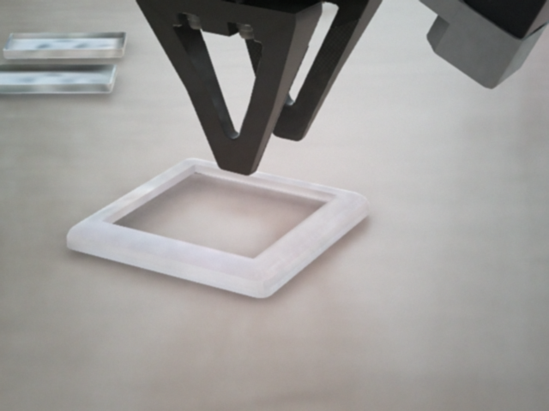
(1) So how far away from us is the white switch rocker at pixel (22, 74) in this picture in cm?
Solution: 67.9
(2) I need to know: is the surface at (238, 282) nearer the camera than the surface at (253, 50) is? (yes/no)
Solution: yes
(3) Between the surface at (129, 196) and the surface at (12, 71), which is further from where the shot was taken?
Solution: surface at (12, 71)
